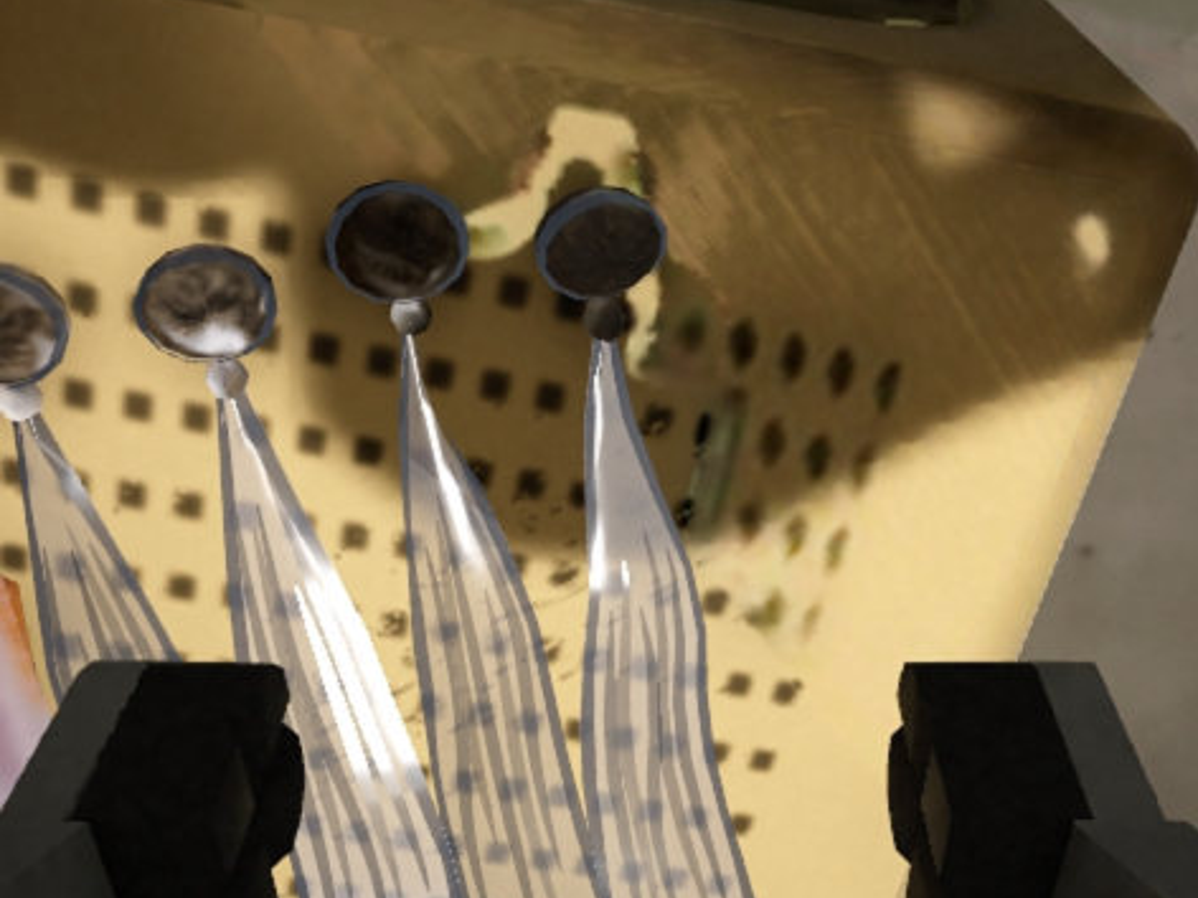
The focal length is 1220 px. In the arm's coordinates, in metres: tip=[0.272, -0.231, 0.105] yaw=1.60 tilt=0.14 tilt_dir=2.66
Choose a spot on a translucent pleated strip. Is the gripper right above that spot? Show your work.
Translucent pleated strip: at (346, 719)
Going straight down, the gripper lands at: (574, 264)
Gap right in the image ≈ -0.049 m
Gap up in the image ≈ -0.096 m
Image right, in the arm's axes = (cos(yaw), sin(yaw)) = (cos(1.60), sin(1.60)) = (-0.029, 1.000)
Image up, in the arm's axes = (-sin(yaw), cos(yaw)) = (-1.000, -0.029)
Move = gap right × image right + gap up × image up = -0.049 × (-0.029, 1.000) + (-0.096) × (-1.000, -0.029) = (0.097, -0.046) m
Target = tip + move = (0.272, -0.231) + (0.097, -0.046) = (0.369, -0.277) m
Distance to move = √(0.097² + (-0.046)²) = 0.107 m
Lined up (within 0.02 m)? 0.107 ≥ 0.02, so no
